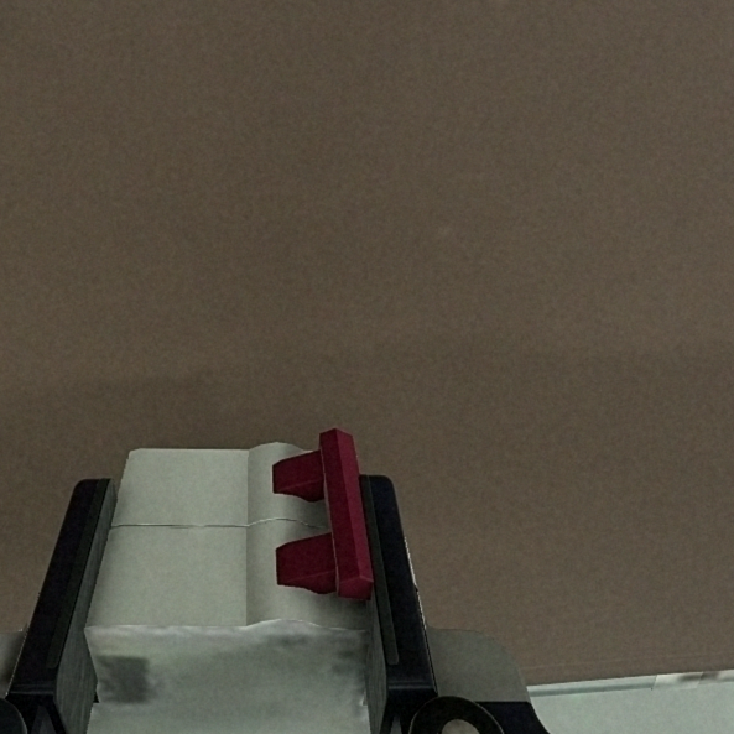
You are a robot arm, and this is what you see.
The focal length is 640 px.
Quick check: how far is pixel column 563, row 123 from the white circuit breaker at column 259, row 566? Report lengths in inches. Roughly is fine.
4 inches
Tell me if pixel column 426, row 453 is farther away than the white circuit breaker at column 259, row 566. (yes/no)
Yes
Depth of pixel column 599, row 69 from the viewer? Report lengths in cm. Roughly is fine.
13 centimeters
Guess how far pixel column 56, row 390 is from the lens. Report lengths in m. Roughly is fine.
0.17 meters
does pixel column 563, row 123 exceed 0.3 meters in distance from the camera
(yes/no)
No
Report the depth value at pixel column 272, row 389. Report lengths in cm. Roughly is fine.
18 centimeters
